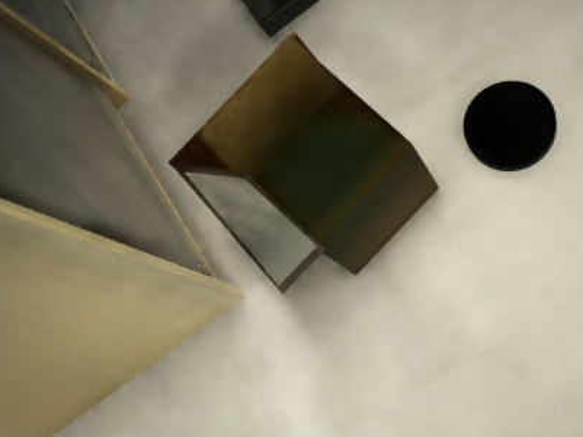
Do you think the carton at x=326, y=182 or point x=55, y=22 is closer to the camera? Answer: It looks like the carton at x=326, y=182 is nearer.
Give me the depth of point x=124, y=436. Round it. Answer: I'd say 84 cm.
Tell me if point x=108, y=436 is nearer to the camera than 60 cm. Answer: no
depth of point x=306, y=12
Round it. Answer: It's 87 cm away.
